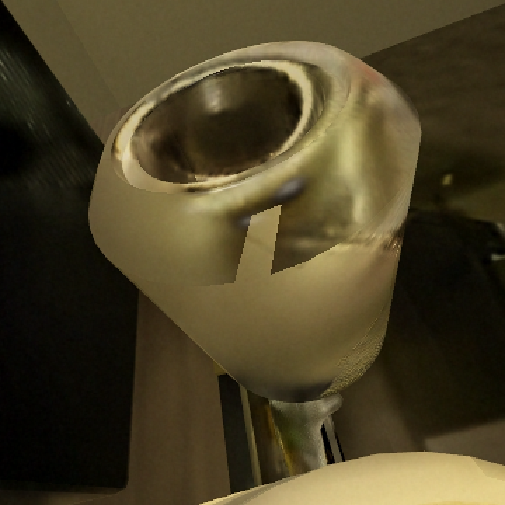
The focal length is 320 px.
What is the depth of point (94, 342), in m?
0.246
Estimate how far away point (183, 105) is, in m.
0.173
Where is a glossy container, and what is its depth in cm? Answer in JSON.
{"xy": [250, 218], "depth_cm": 10.2}
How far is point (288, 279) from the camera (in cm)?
10.8
